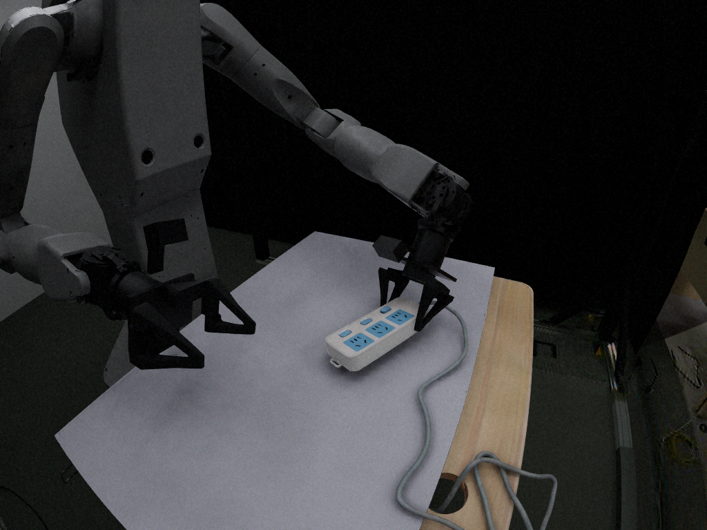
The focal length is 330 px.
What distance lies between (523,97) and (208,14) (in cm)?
132.0

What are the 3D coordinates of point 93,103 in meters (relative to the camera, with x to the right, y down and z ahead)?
(-0.485, -0.301, 0.440)

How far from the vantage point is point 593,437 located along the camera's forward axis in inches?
36.77

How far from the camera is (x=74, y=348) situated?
136.0 cm

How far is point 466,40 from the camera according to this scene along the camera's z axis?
4.138 ft

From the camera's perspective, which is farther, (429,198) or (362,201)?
(362,201)

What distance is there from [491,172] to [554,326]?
0.84 metres

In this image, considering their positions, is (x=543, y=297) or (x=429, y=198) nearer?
(x=429, y=198)

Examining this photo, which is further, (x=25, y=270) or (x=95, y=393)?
(x=95, y=393)

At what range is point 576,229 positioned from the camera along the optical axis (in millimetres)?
1441

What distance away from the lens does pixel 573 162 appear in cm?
129.5

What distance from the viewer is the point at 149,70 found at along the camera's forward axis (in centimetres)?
41.9

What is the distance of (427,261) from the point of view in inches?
20.26

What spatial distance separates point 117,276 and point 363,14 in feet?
5.72

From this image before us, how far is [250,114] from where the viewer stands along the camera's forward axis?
66.94 inches

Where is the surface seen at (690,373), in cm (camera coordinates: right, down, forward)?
(179.4, 57.5, 106.0)

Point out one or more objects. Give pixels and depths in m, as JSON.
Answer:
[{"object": "white power strip", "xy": [389, 322], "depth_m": 0.507}]

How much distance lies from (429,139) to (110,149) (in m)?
1.47
